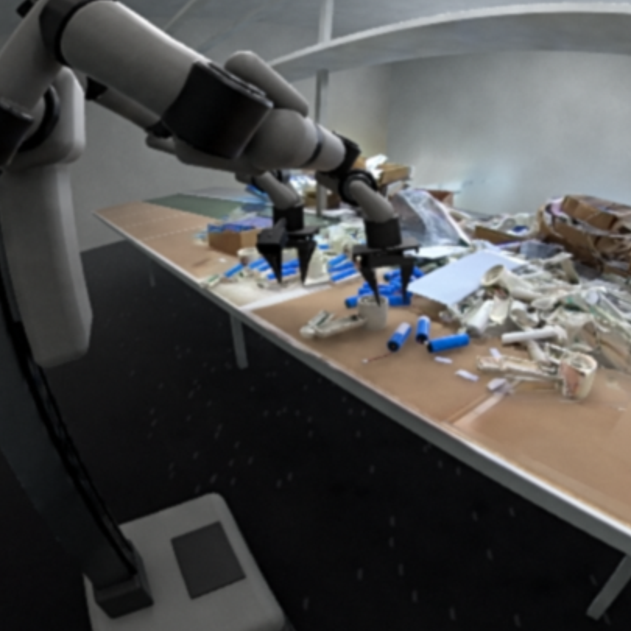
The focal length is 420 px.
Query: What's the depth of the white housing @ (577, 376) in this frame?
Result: Roughly 50cm
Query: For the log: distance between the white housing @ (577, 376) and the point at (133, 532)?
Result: Roughly 113cm
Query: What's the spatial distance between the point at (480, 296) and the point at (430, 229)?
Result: Roughly 53cm
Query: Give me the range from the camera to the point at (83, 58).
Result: Roughly 32cm
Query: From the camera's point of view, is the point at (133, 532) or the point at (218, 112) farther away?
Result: The point at (133, 532)
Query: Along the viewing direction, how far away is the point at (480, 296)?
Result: Roughly 77cm
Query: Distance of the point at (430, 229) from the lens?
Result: Roughly 124cm
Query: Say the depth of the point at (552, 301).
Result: Roughly 63cm
